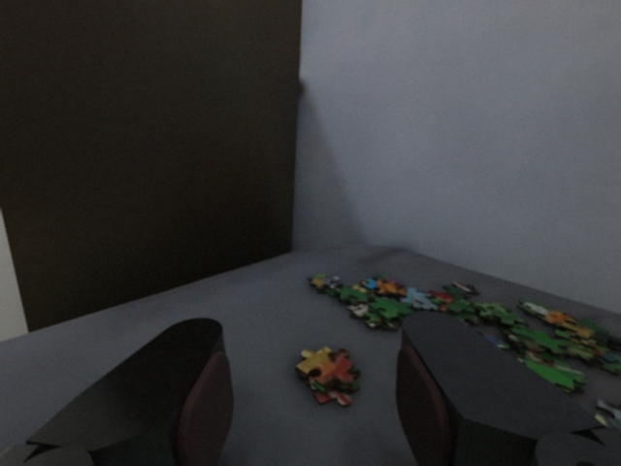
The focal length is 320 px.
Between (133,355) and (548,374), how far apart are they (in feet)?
0.75

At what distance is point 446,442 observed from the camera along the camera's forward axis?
77 millimetres

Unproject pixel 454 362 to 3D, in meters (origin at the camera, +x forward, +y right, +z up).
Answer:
(0.089, 0.040, -0.036)

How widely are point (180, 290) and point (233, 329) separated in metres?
0.08

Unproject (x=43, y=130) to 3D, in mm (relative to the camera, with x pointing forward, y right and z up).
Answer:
(303, -251, 96)

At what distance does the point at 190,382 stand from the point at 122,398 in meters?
0.02

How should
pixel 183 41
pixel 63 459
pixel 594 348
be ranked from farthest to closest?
pixel 183 41 > pixel 594 348 > pixel 63 459

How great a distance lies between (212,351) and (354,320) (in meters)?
0.18

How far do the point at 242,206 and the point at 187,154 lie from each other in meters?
0.11

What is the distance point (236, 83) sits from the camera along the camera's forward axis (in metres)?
0.44

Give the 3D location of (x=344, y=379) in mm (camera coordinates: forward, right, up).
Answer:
(184, 20, -83)

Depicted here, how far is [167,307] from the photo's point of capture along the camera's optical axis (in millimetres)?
261

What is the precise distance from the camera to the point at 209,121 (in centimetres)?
42.1

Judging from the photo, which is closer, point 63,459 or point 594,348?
point 63,459

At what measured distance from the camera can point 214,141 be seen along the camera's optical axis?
1.422 ft

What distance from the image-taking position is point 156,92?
1.203 feet

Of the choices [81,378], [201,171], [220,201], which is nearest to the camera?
[81,378]

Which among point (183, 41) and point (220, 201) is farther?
point (220, 201)

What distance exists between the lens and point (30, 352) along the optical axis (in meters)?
0.20

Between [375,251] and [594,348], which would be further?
[375,251]

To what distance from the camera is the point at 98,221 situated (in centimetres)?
35.4

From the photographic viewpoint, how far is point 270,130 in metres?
0.50

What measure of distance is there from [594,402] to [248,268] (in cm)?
28.7
